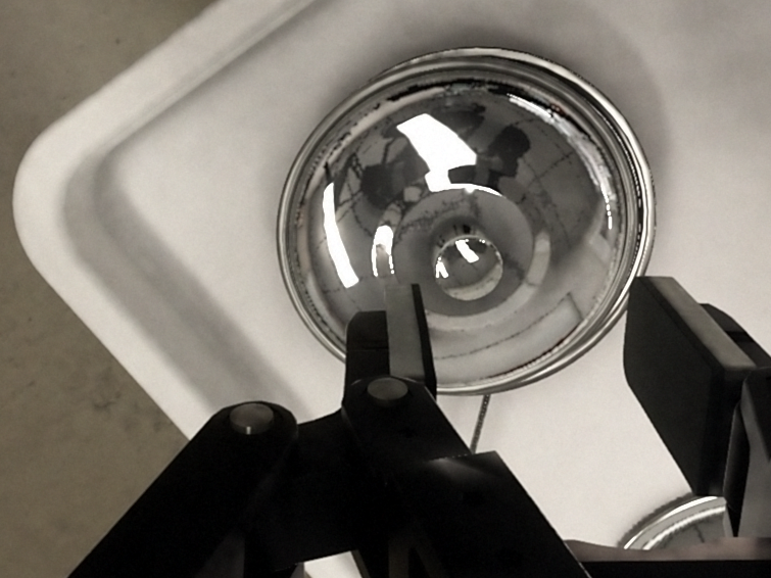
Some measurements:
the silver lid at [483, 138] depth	0.217 meters.
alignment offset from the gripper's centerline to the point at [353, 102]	Left 0.030 meters; up 0.028 meters.
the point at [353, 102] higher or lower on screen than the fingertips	Higher.
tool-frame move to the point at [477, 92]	Left 0.001 meters; up 0.031 meters; forward 0.064 meters.
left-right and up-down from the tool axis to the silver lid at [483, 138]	Right 0.001 meters; up 0.021 meters.
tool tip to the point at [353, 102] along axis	0.068 meters.
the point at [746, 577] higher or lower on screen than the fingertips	Lower.
